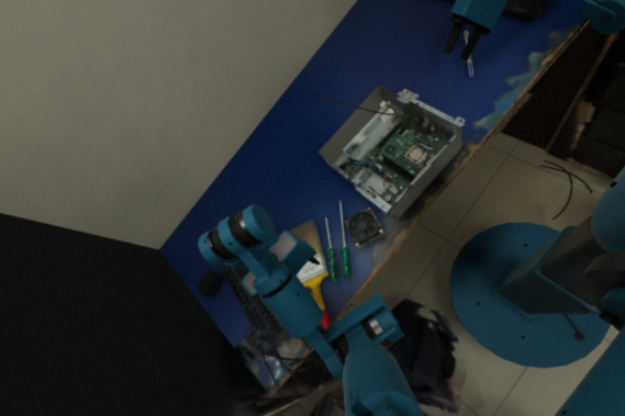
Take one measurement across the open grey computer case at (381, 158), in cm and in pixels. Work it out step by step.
True span ~ 30.0 cm
Endpoints: (354, 189), (429, 106)
Span in the image = sqrt((429 - 354)**2 + (189 - 106)**2) = 112 px
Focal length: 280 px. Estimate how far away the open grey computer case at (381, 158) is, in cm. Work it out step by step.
Distance = focal length * true span / span in the image = 280 * 30.0 / 112 = 75.0 cm
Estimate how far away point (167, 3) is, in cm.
70.7
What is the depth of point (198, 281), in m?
0.94
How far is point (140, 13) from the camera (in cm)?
68.0
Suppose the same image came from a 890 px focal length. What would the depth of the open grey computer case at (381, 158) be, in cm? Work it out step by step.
Distance = focal length * true span / span in the image = 890 * 30.0 / 112 = 238.4 cm
